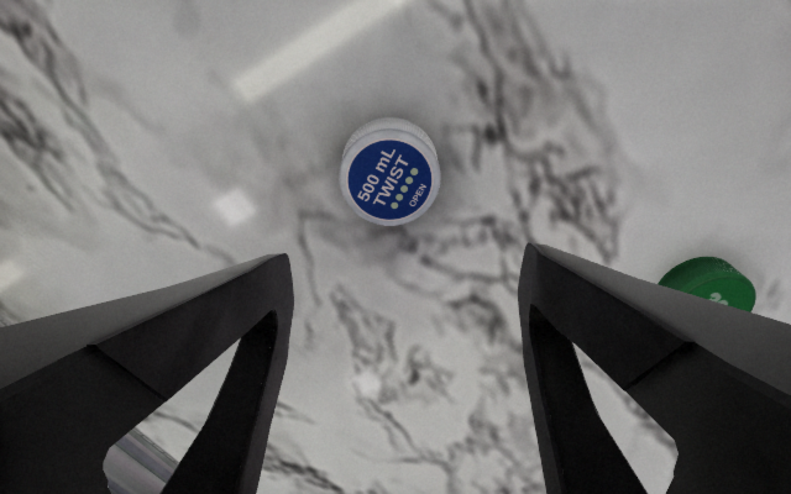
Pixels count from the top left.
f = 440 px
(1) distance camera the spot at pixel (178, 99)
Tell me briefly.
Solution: Around 13.2 cm.
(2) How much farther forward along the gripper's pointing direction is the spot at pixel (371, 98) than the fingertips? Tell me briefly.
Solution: 5.5 cm or so.
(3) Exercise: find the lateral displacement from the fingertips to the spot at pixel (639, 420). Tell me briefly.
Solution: 11.1 cm to the right, roughly.
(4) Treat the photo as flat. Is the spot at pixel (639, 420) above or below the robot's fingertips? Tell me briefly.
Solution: The spot at pixel (639, 420) appears below the robot's fingertips in the photo.
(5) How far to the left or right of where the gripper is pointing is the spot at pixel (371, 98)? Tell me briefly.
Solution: Best guess: 0.7 cm to the left.
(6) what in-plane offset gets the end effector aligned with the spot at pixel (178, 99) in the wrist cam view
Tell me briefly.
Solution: Approximately 6.5 cm to the left and 2.8 cm up.
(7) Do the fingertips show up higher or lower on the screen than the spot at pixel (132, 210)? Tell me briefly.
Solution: In the picture, the fingertips appear lower than the spot at pixel (132, 210).
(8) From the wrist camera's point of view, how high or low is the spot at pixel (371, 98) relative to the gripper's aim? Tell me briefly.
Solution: A correction of 2.8 cm up.
